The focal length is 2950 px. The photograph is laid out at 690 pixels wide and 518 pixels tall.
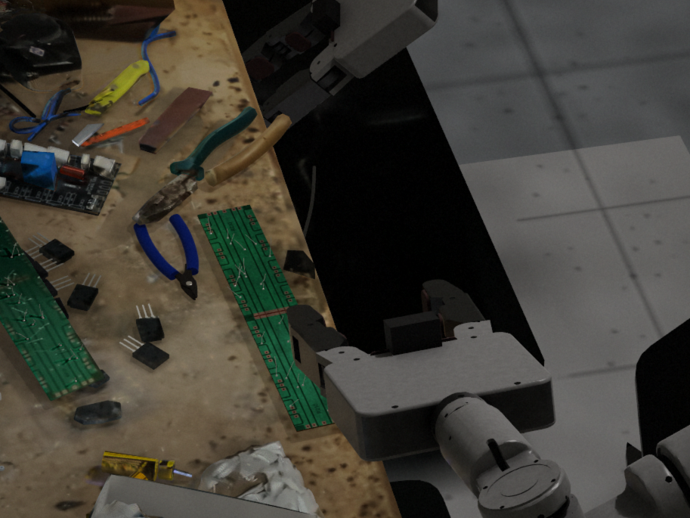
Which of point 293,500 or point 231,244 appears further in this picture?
point 231,244

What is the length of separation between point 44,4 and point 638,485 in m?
1.090

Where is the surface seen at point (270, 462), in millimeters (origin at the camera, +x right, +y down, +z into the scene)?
(-63, 171, 2478)

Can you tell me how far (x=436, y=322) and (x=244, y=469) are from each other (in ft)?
0.841

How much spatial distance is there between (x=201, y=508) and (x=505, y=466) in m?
0.355

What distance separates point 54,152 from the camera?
278.0 cm

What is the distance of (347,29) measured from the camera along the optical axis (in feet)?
10.955

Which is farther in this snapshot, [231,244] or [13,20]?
[13,20]

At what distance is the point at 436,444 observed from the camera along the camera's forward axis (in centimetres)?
221.8

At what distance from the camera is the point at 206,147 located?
2789 mm

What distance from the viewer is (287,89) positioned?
11.048 feet

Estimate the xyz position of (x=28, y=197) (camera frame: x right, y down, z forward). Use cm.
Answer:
(-29.4, -5.7, 274.4)

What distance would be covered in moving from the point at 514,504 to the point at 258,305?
2.082 ft

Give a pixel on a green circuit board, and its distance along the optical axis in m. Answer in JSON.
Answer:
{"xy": [39, 310], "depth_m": 2.608}

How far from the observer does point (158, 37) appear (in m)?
2.935

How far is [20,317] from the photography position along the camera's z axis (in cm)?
260.3

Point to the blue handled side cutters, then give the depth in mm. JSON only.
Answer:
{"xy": [185, 238], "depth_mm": 2699}

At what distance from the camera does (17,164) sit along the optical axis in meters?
2.779

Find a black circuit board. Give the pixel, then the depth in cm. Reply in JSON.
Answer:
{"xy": [7, 178], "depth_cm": 276.3}

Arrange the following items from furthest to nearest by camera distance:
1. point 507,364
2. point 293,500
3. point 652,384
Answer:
1. point 652,384
2. point 293,500
3. point 507,364
